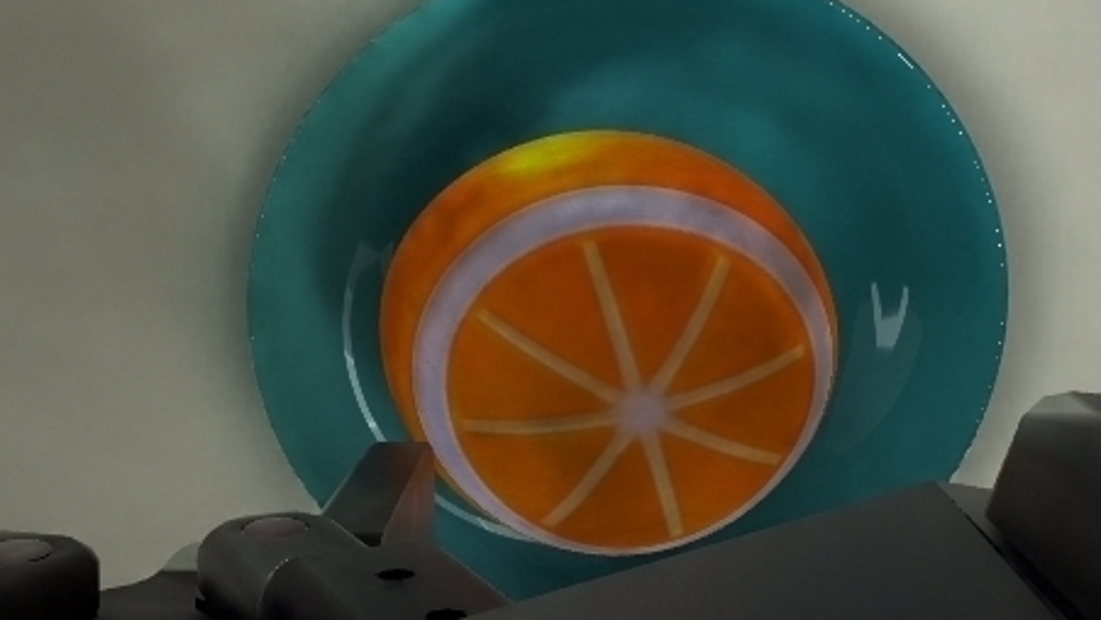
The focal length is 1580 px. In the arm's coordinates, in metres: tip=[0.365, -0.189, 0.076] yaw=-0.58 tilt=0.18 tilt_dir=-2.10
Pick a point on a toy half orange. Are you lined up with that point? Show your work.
Toy half orange: at (679, 399)
Spot straight below the gripper: (716, 469)
Gap right in the picture ≈ -0.004 m
Gap up in the picture ≈ 0.010 m
Picture right, in the arm's axes = (cos(yaw), sin(yaw)) = (cos(-0.58), sin(-0.58)) = (0.836, -0.548)
Picture up, in the arm's axes = (-sin(yaw), cos(yaw)) = (0.548, 0.836)
Move = gap right * picture right + gap up * picture up = -0.004 * (0.836, -0.548) + 0.010 * (0.548, 0.836) = (0.002, 0.011) m
New position = tip + move = (0.365, -0.189) + (0.002, 0.011) = (0.367, -0.178) m
Distance to move = sqrt(0.002^2 + 0.011^2) = 0.011 m
Lined up (within 0.02 m)? 0.011 < 0.02, so yes
